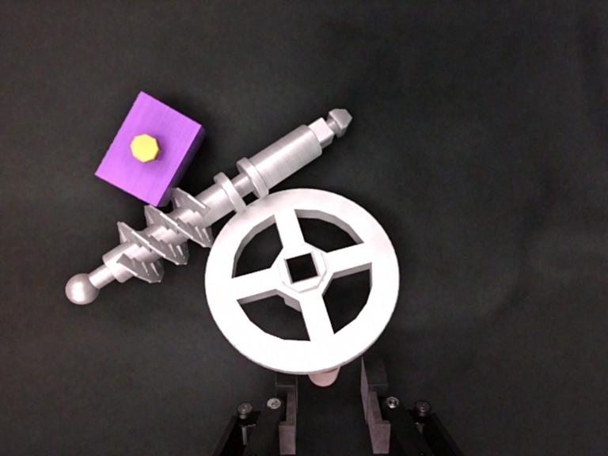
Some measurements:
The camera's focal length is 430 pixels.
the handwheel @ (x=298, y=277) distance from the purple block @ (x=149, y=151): 74 mm.
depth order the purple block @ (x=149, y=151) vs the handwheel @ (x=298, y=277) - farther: The handwheel.
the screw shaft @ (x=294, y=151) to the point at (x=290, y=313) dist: 69 mm.
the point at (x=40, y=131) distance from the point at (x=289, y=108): 98 mm.
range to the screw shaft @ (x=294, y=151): 168 mm.
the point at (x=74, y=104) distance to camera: 170 mm.
